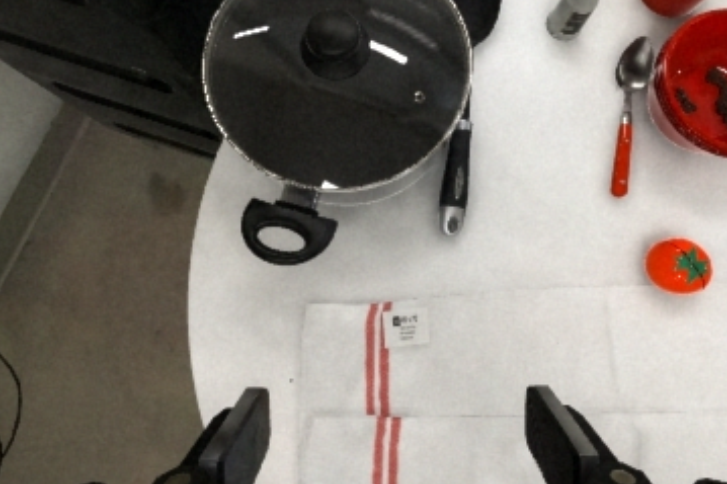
1. tell me up or down in the wrist image to point at the black cooking pot near (298, 221)
up
2. tell me up or down in the wrist image to point at the glass pot lid near (385, 82)
up
3. tell me up or down in the wrist image to point at pixel (325, 33)
up
4. Robot, how far forward along the gripper's pointing direction is pixel (325, 33) from your fingertips? Give it in inches.
8.0 in
5. can u tell if the black cooking pot near (298, 221) is left or right of gripper
left
6. The glass pot lid near (385, 82) — how far ahead of the fingertips along the approach axis? Give it in inches.
8.9 in
7. How far left or right of the fingertips is the glass pot lid near (385, 82)? Give it in inches.
0.3 in left
